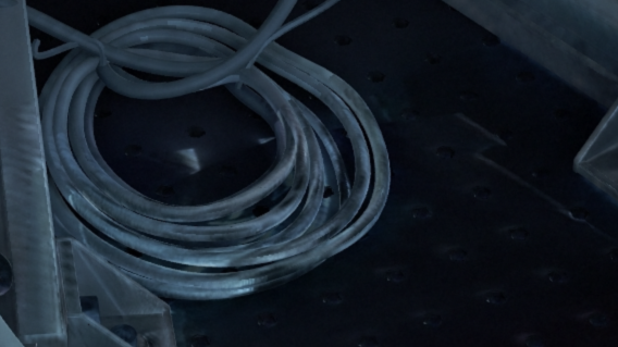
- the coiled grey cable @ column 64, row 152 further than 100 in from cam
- Nope
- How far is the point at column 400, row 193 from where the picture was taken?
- Around 41.7 in
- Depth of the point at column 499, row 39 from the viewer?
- Around 44.6 in
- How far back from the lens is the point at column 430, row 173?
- Around 42.0 in
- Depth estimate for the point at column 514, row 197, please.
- Around 41.7 in
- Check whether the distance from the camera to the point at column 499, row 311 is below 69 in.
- Yep
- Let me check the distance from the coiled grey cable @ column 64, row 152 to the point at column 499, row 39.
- Around 7.5 in
